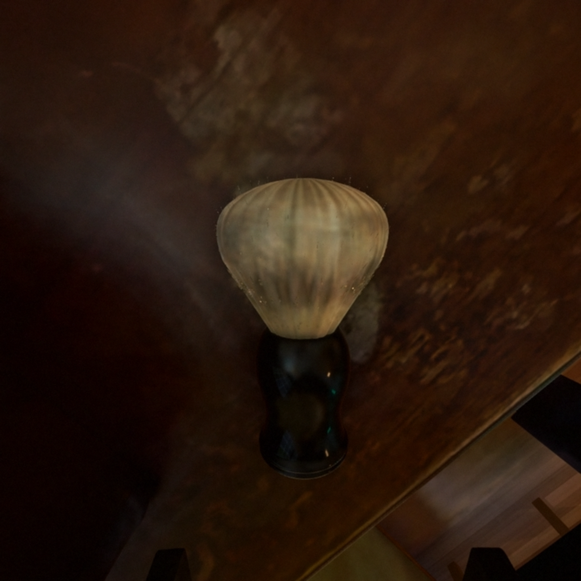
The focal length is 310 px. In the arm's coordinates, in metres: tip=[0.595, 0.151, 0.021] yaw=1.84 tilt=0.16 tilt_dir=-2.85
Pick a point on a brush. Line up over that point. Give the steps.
Brush: at (335, 238)
Going straight down, the gripper lands at: (318, 476)
Error right in the picture ≈ 0.003 m
Error up in the picture ≈ 0.084 m
Picture right, in the arm's axes = (cos(yaw), sin(yaw)) = (cos(1.84), sin(1.84)) = (-0.266, 0.964)
Picture up, in the arm's axes = (-sin(yaw), cos(yaw)) = (-0.964, -0.266)
Move = error right * picture right + error up * picture up = 0.003 * (-0.266, 0.964) + 0.084 * (-0.964, -0.266) = (-0.082, -0.019) m
Goal = tip + move = (0.595, 0.151) + (-0.082, -0.019) = (0.513, 0.132) m
Length of the move = sqrt((-0.082)^2 + (-0.019)^2) = 0.084 m
Lined up before moving (within 0.02 m)? 0.084 >= 0.02, so no
